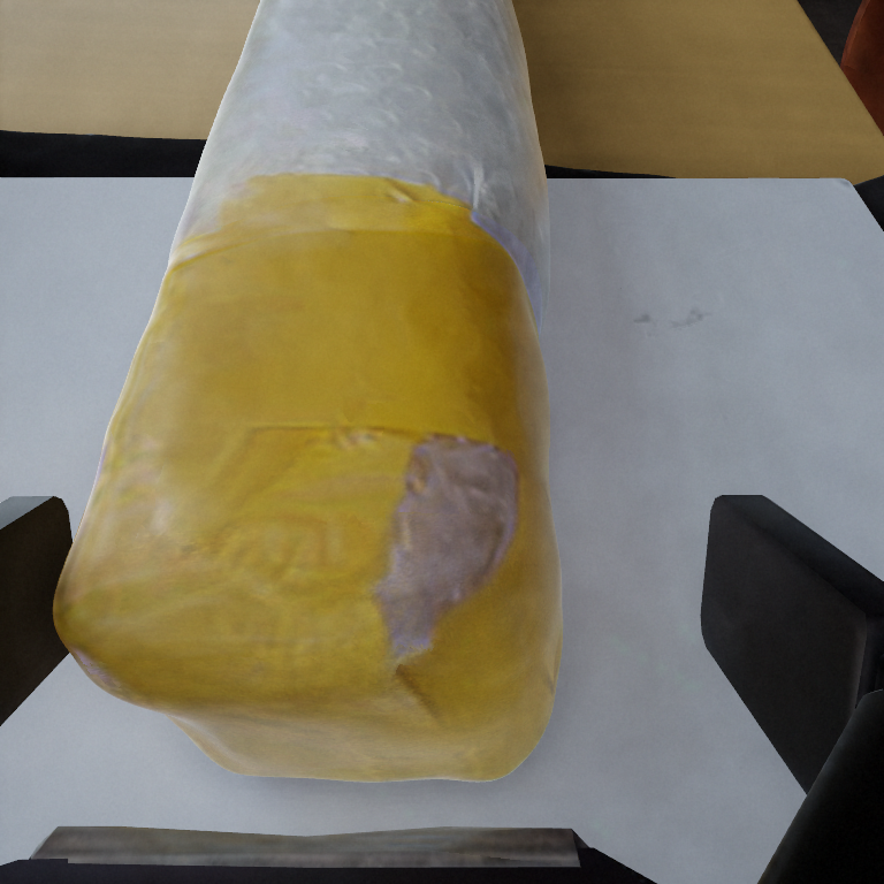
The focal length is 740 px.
Where is point column 338, row 62 left-right relative to the gripper fingers, and how far? Give it in cm. Return JSON. Count right as positive.

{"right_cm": -1.4}

fingertips to point column 615, row 578, full move in tool frame pls
Give it in cm. Return JSON. Use signs: + is right and up and forward.

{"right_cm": 4.2, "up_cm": -2.2, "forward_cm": 3.1}

Hey, is point column 106, row 111 within 18 cm of your fingertips right now? Return JSON.

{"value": false}

how much further does the gripper need to advance to be level with point column 338, row 62
Give it in cm. Return JSON.

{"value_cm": 5.4}

